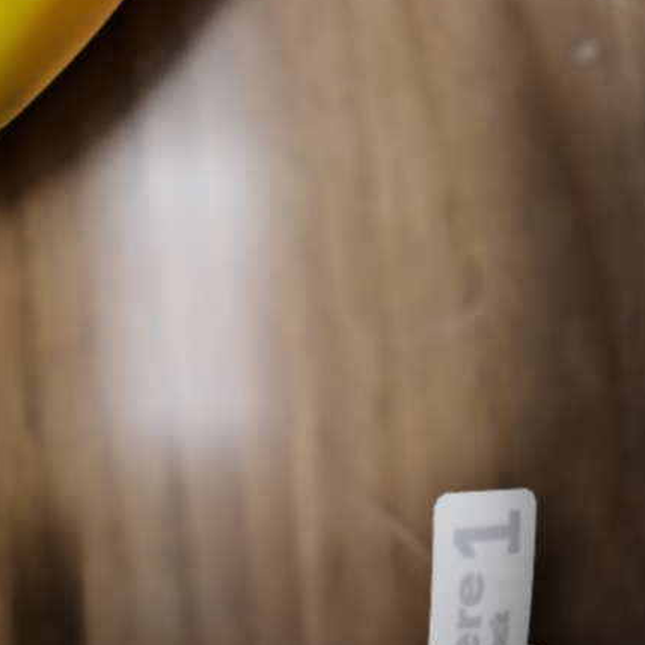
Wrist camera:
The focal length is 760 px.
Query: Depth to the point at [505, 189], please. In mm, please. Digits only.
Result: 75
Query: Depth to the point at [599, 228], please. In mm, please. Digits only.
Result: 74
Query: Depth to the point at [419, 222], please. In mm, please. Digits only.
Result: 74
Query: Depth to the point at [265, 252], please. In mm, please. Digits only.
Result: 75
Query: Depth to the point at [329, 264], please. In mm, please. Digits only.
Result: 74
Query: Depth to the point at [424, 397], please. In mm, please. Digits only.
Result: 73
